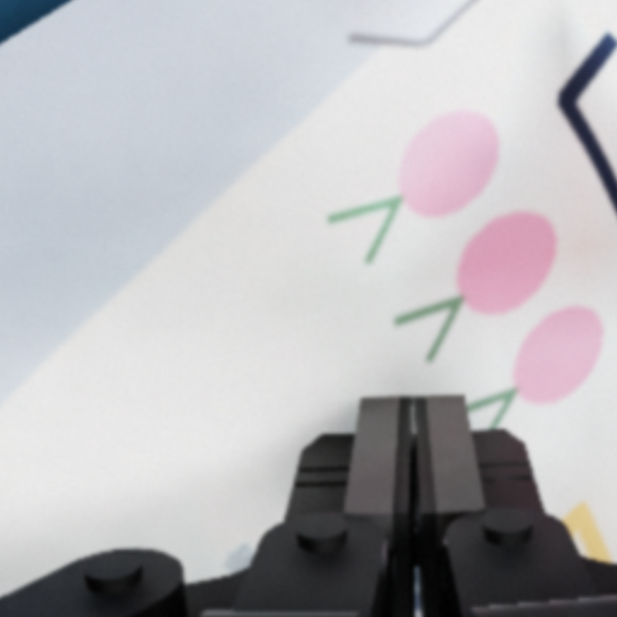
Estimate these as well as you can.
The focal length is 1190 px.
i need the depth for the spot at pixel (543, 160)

15.4 cm.

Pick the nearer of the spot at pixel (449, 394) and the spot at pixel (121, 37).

The spot at pixel (121, 37).

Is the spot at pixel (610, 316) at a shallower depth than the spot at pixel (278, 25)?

No.

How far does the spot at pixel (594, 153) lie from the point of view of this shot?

15.6 cm.

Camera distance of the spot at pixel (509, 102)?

15.2 cm.

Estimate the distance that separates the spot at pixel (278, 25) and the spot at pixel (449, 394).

5.3 cm.

